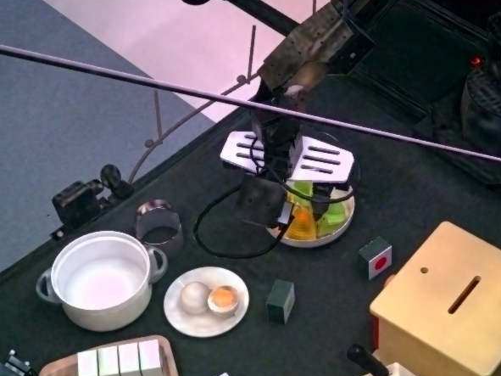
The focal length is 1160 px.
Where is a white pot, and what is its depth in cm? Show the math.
Location: (97, 272)
Edges: (75, 324), (124, 233)
Size in the image = √((124 − 75)² + (324 − 233)²) = 103 px
Real size ≈ 12.0 cm
Distance from the camera = focal length × real size ÷ size in the image = 1160 × 12.0 ÷ 103 = 135.1 cm
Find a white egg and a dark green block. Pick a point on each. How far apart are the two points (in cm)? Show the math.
White egg: pixel (191, 300), depth ≈ 134.3 cm
Dark green block: pixel (284, 291), depth ≈ 133.4 cm
Gap across the image ≈ 10.9 cm
Depth gap = 134.3 − 133.4 = 0.9 cm
Straight-line distance = √(gap across the image² + depth gap²) = √(10.9² + 0.9²) = 10.9 cm
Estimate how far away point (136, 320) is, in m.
1.358
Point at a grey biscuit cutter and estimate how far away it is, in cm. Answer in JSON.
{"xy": [158, 216], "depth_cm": 143.9}
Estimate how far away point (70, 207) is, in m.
1.422
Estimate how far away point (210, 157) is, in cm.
153.1
